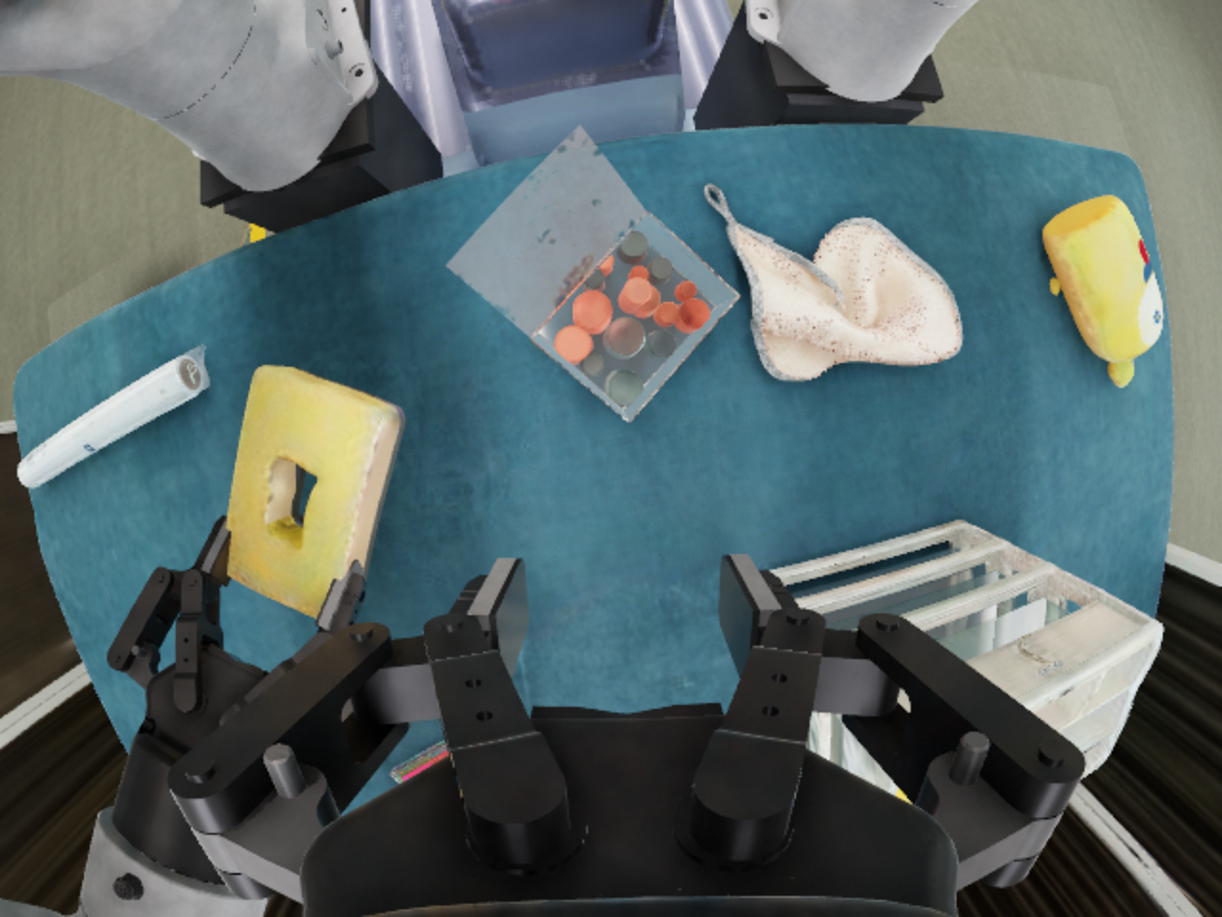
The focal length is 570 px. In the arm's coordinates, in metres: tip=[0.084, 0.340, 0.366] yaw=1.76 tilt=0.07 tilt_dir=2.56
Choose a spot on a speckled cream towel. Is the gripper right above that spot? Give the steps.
Speckled cream towel: pixel (865, 298)
Where the gripper would land: (602, 449)
Offset right in the image ≈ 0.203 m
Offset up in the image ≈ 0.115 m
Image right, in the arm's axes = (cos(yaw), sin(yaw)) = (cos(1.76), sin(1.76)) = (-0.188, 0.982)
Image up, in the arm's axes = (-sin(yaw), cos(yaw)) = (-0.982, -0.188)
Move = offset right × image right + offset up × image up = 0.203 × (-0.188, 0.982) + 0.115 × (-0.982, -0.188) = (-0.151, 0.178) m
New position = tip + move = (0.084, 0.340) + (-0.151, 0.178) = (-0.067, 0.518) m
Length of the move = √((-0.151)² + 0.178²) = 0.233 m
Lined up (within 0.02 m)? 0.233 ≥ 0.02, so no
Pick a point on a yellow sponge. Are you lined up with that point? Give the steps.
Yellow sponge: pixel (268, 541)
Where the gripper would land: (602, 449)
Offset right in the image ≈ -0.163 m
Offset up in the image ≈ -0.013 m
Image right, in the arm's axes = (cos(yaw), sin(yaw)) = (cos(1.76), sin(1.76)) = (-0.188, 0.982)
Image up, in the arm's axes = (-sin(yaw), cos(yaw)) = (-0.982, -0.188)
Move = offset right × image right + offset up × image up = -0.163 × (-0.188, 0.982) + (-0.013) × (-0.982, -0.188) = (0.043, -0.158) m
New position = tip + move = (0.084, 0.340) + (0.043, -0.158) = (0.127, 0.182) m
Length of the move = √(0.043² + (-0.158)²) = 0.164 m
Lined up (within 0.02 m)? 0.164 ≥ 0.02, so no
